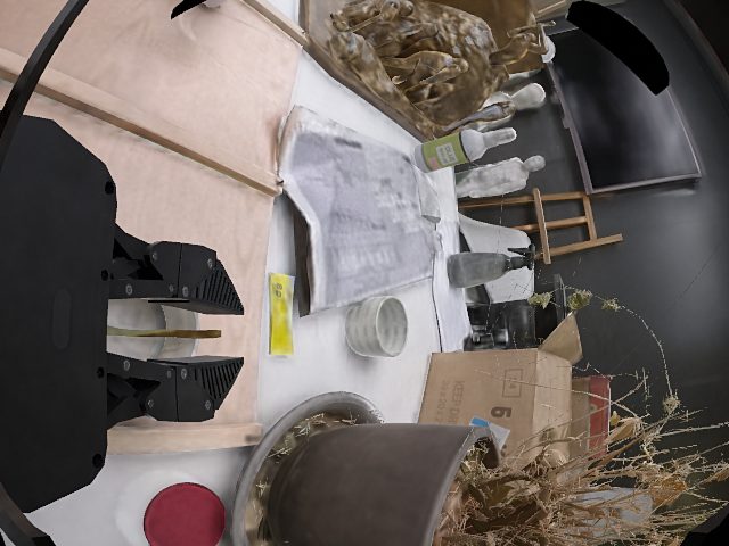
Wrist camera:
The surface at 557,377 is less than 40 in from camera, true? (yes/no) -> yes
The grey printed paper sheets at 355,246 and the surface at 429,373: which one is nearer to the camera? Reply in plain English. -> The closer one is the grey printed paper sheets at 355,246.
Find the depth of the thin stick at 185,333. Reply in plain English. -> The thin stick at 185,333 sits about 7.9 in away.
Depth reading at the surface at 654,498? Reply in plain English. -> 8.0 in or so.
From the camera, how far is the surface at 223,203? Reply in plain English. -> 12.6 in from the camera.
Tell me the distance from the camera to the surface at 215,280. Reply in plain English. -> 6.5 in, roughly.
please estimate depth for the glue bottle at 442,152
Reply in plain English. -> The depth is 26.8 in.
